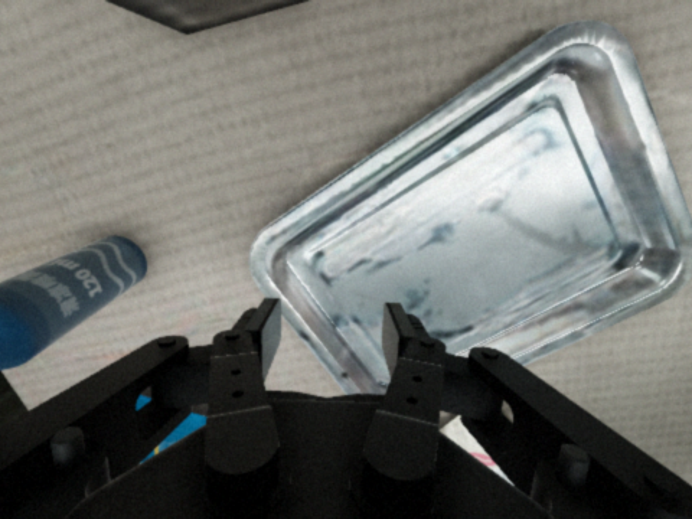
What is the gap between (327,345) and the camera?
10.11 inches

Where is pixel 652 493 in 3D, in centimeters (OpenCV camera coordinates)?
(5.4, 4.1, 6.2)

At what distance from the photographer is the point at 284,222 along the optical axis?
0.727 feet

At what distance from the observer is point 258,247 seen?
0.748 feet

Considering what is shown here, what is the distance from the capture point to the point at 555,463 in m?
0.077

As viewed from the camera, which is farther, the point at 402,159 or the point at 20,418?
the point at 402,159

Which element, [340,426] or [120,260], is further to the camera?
[120,260]

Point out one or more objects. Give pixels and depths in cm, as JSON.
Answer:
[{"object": "blue bottle", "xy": [78, 277], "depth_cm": 19.5}]

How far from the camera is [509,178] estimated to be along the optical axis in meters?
0.224

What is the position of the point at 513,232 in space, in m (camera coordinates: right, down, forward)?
(0.113, -0.018, 0.237)

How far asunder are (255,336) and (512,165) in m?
0.191

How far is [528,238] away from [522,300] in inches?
1.86

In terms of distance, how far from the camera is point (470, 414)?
108 millimetres

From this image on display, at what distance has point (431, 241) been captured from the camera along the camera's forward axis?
9.47 inches

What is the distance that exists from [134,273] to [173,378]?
6.64 inches

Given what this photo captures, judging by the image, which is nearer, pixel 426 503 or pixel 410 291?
pixel 426 503

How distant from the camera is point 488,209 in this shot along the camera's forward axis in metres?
0.232

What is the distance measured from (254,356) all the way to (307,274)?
0.163m
